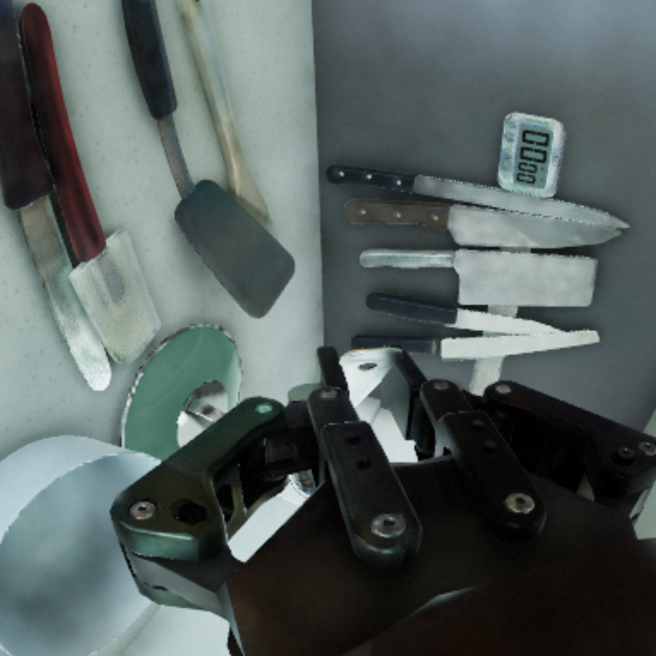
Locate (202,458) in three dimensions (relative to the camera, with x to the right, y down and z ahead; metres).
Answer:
(-0.028, 0.030, 0.093)

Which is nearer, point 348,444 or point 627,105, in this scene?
point 348,444

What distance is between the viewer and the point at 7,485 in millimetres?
184

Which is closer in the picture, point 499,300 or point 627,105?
point 627,105

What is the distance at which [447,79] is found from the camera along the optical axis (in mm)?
407

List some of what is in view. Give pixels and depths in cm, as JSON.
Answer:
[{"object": "dark handled utensil", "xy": [16, 120], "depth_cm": 16.4}, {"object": "scraper", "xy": [108, 266], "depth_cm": 25.8}, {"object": "cleaver", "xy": [489, 271], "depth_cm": 49.3}]

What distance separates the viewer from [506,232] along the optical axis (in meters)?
0.457

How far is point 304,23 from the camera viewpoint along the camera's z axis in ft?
1.348

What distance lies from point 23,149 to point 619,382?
0.670m

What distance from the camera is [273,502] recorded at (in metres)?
0.547

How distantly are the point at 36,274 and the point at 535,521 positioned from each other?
0.270 metres

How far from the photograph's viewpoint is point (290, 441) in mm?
115

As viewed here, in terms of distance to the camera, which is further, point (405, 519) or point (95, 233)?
point (95, 233)

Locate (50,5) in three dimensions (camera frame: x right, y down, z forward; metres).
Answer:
(-0.159, -0.182, 0.164)

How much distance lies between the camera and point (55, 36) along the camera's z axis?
17.7 cm

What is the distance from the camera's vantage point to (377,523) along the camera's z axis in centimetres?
6.9

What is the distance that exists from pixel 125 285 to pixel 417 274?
0.378m

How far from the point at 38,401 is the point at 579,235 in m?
0.523
